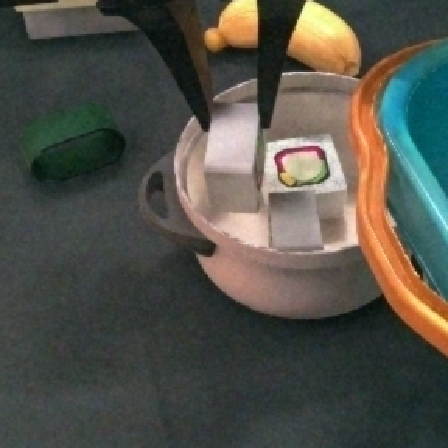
In the real world, how long is the white toy sushi located at (237, 131)?
5.0cm
Could you tell me whether the green toy seaweed located at (86, 151) would fit into a gap 2cm wide? True or false?
False
Which one is farther, camera-wise: the green toy seaweed located at (86, 151) or the white toy sushi located at (237, 131)?
The green toy seaweed
I'm curious how long the green toy seaweed located at (86, 151) is.
5.0cm
